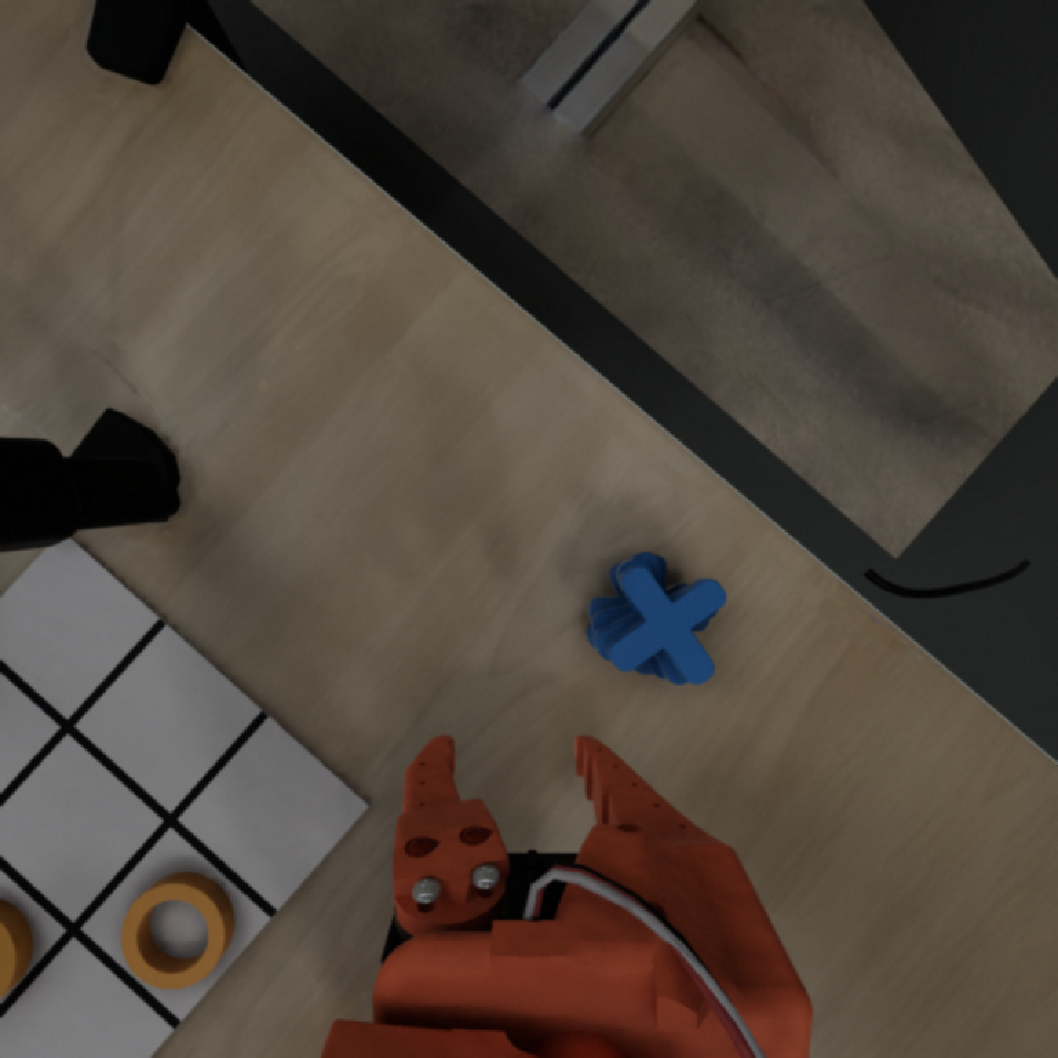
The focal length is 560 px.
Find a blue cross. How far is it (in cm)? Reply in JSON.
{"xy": [681, 644], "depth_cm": 19.9}
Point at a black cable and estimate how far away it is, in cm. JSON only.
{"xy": [1017, 571], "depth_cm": 33.9}
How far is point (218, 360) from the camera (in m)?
0.246
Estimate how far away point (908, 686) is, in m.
0.243
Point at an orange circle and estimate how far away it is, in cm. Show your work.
Position in the image: (218, 912)
Edge pixels: (142, 894), (214, 966)
Size in the image = sqrt((214 - 142)**2 + (966 - 894)**2) = 102 px
True size ~ 4.1 cm
Distance from the camera = focal length * true size / size in the image = 560 * 4.1 / 102 = 22.5 cm
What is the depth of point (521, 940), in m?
0.081
